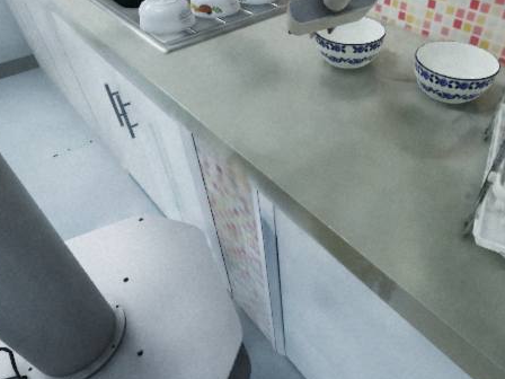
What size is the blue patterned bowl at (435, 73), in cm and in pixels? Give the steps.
Actual size ≈ 14.6 cm
Edges: (415, 72), (499, 72)
Size in pixels = 499 - 415 = 84 px
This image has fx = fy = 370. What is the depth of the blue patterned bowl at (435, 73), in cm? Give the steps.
Distance from the camera = focal length * actual size / size in pixels = 370 * 14.6 / 84 = 64.3 cm
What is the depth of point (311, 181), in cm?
54.7
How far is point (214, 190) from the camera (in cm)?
84.3
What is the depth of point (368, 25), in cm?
83.7
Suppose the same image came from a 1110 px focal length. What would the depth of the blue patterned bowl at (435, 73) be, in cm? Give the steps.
Distance from the camera = focal length * actual size / size in pixels = 1110 * 14.6 / 84 = 192.9 cm
